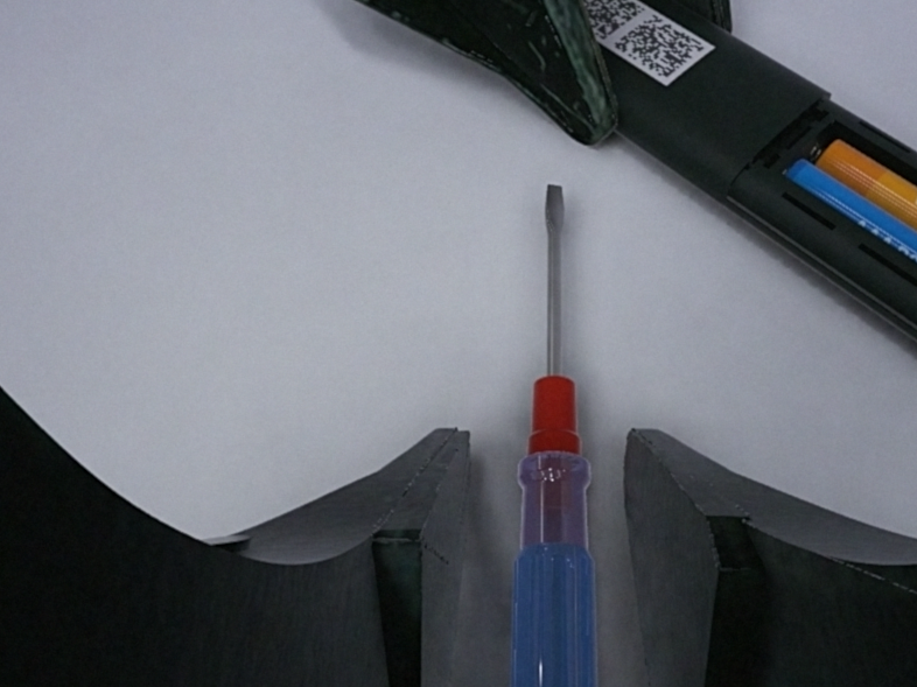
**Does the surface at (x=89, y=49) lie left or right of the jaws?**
Should be left.

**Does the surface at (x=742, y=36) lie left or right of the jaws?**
Should be right.

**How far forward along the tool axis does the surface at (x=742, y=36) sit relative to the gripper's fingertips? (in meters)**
0.121 meters in the pointing direction.

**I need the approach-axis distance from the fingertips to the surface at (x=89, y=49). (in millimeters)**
About 118 millimeters, forward only.

